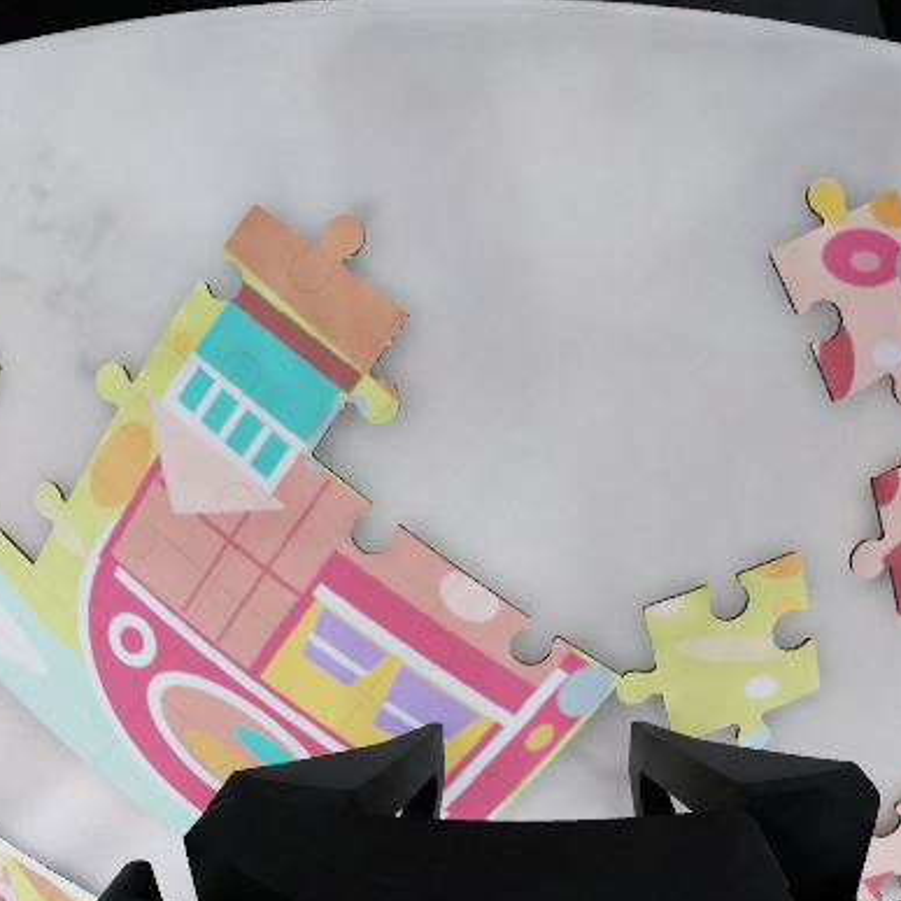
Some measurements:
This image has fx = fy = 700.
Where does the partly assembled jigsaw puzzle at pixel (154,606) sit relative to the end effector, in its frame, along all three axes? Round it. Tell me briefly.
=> Travel 4 in to the left, 1 in up and 1 in forward.
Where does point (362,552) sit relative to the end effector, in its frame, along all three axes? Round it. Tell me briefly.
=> Travel 2 in to the left, 2 in up and 1 in forward.
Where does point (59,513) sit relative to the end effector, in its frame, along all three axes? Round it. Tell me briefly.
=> Travel 6 in to the left, 2 in up and 1 in forward.
